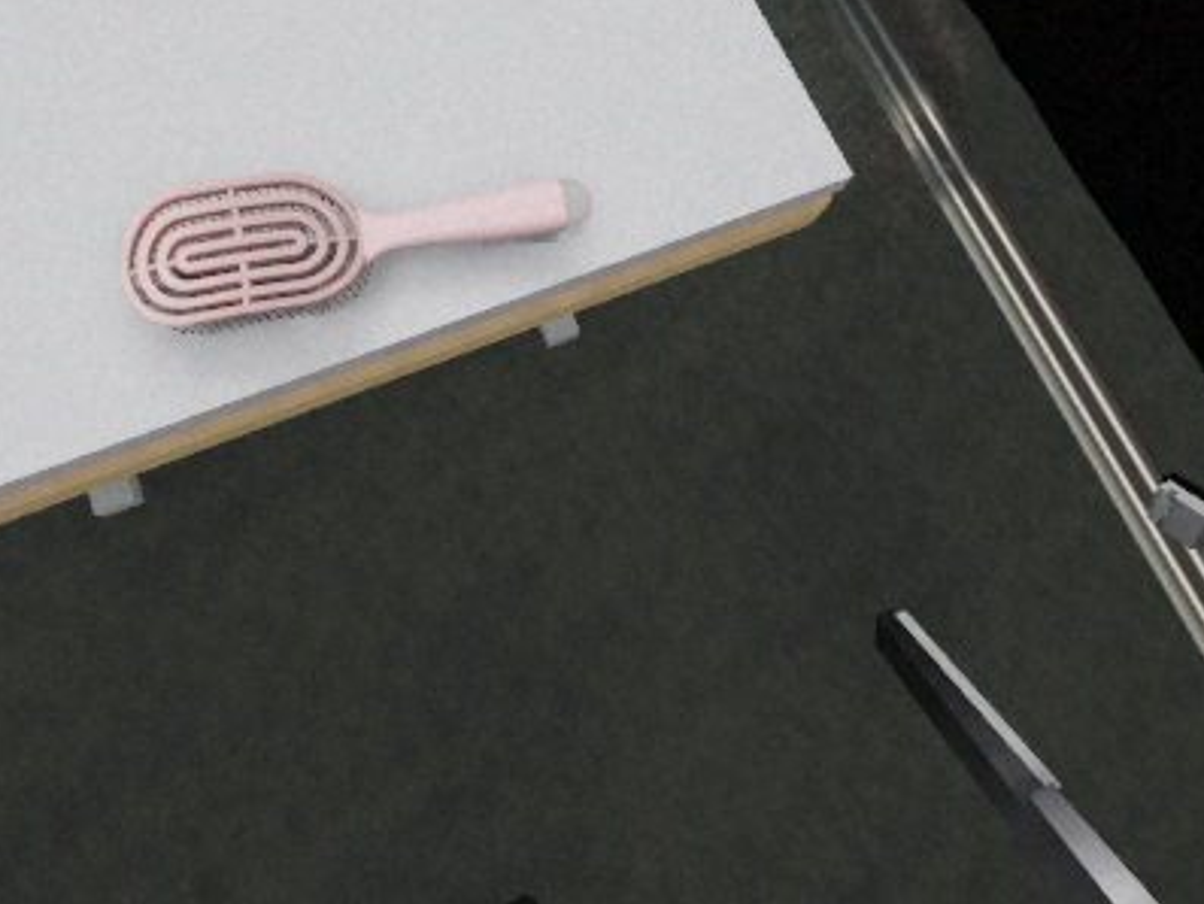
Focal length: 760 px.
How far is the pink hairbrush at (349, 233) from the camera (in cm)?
37.7
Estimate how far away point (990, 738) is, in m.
0.15
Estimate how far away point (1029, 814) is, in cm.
13.9
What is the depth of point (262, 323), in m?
0.39
